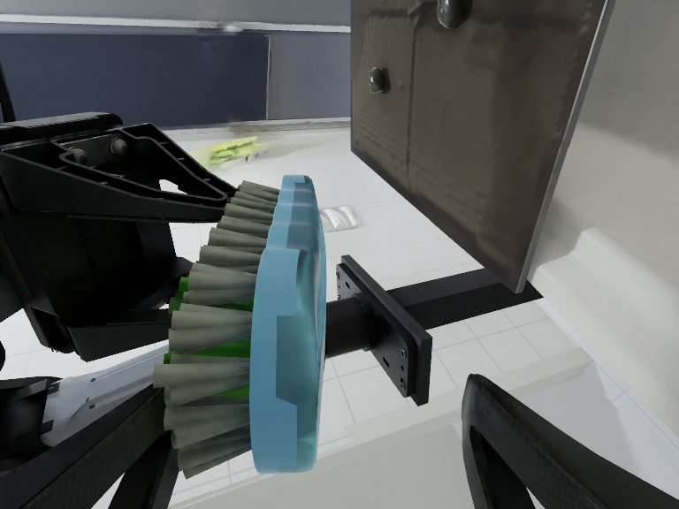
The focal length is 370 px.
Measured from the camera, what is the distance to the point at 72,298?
15.8 centimetres

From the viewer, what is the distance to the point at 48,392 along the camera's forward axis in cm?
36.0

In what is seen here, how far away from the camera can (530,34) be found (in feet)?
0.567

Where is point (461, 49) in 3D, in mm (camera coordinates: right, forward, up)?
(73, 221, 123)

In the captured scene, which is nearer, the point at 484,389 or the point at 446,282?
the point at 484,389

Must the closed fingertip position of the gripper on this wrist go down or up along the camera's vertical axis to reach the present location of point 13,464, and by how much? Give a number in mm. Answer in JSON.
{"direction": "down", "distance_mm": 147}

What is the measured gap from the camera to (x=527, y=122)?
0.606ft

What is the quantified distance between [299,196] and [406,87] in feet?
0.666

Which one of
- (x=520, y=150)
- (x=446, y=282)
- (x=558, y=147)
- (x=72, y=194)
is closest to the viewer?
(x=72, y=194)

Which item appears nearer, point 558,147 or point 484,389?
point 484,389

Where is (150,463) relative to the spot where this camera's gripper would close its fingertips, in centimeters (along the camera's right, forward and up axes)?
(-3.8, -1.2, -1.0)

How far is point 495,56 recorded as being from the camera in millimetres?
196

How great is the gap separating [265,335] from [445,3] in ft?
0.731

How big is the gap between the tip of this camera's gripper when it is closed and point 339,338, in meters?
0.304

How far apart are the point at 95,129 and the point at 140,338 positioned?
0.306 feet

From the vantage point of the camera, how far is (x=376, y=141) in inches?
14.52

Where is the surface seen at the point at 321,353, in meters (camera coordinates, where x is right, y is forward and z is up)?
(-0.004, 0.080, -0.022)

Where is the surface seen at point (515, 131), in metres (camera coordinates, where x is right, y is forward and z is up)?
(0.093, 0.193, 0.065)

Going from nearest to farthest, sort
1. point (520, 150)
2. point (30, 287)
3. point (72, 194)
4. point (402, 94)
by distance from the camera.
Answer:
point (72, 194)
point (30, 287)
point (520, 150)
point (402, 94)

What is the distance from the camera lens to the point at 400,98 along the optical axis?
30.3 centimetres

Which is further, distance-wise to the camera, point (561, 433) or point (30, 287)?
point (30, 287)

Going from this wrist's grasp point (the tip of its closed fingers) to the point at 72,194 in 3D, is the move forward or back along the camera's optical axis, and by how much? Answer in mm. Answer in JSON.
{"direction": "forward", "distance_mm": 32}

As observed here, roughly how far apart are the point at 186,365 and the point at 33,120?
0.142 meters

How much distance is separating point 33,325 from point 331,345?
0.270 m

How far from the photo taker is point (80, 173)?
13.1cm

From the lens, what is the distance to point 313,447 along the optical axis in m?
0.081

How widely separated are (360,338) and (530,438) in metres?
0.342
